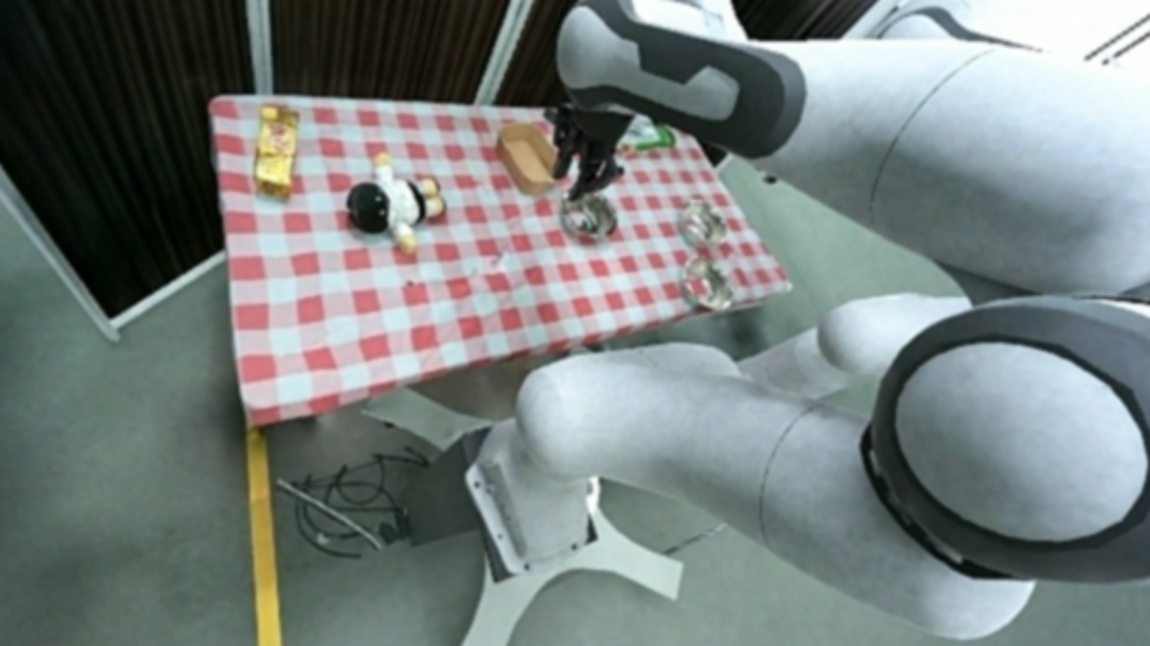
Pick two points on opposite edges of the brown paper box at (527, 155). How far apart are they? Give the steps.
Real size ≈ 17.4 cm
Opposite edges: (509, 124), (549, 190)
Apparent size = sqrt((549 - 509)^2 + (190 - 124)^2) = 77 px
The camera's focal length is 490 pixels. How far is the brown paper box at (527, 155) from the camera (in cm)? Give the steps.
Distance = focal length * real size / apparent size = 490 * 17.4 / 77 = 110.7 cm
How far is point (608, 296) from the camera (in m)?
1.01
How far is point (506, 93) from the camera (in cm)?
132.5
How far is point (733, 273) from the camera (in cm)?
121.7
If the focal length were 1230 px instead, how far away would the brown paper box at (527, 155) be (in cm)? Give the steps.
Distance = focal length * real size / apparent size = 1230 * 17.4 / 77 = 277.9 cm
